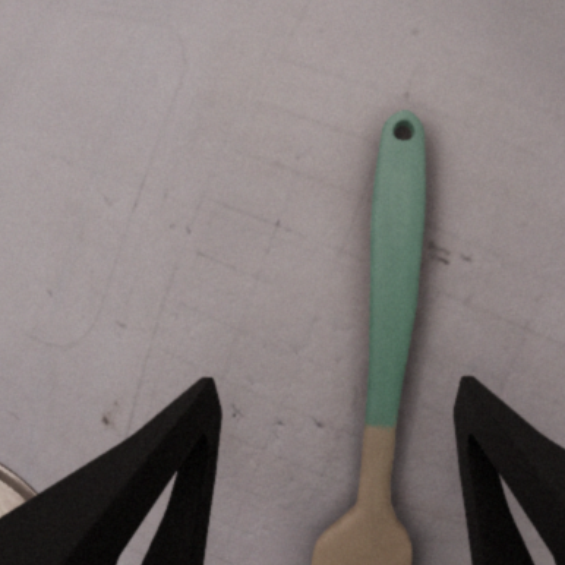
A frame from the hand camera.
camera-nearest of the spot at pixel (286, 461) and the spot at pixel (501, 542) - The spot at pixel (501, 542)
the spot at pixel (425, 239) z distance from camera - 14.4 cm
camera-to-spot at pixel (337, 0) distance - 14.8 cm
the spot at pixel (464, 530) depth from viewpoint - 14.4 cm
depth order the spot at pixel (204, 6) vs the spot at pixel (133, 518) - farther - The spot at pixel (204, 6)
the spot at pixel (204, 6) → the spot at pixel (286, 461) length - 18.5 cm
